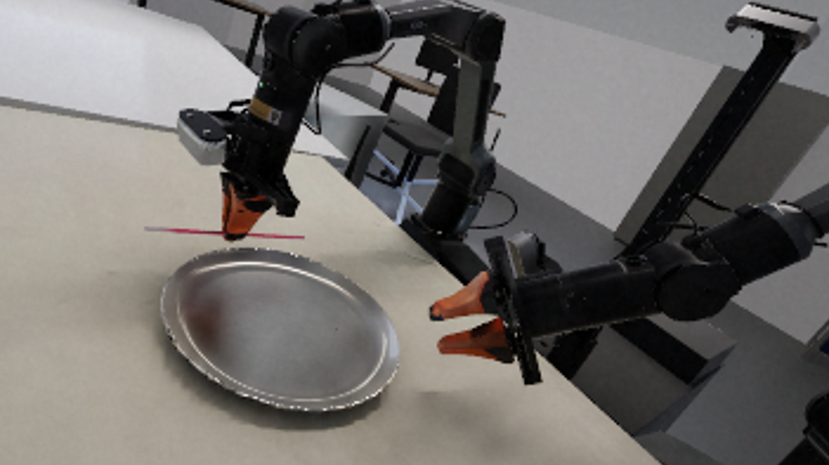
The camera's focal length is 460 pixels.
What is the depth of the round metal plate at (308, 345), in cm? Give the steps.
True span: about 25.8 cm
Opposite edges: (163, 290), (396, 368)
Span in pixels = sqrt((396 - 163)^2 + (368 - 290)^2) = 246 px
Distance from the camera = focal length * true span / span in pixels = 460 * 25.8 / 246 = 48.2 cm
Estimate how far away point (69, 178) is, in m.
0.62
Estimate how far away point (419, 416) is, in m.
0.47
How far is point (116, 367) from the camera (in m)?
0.39
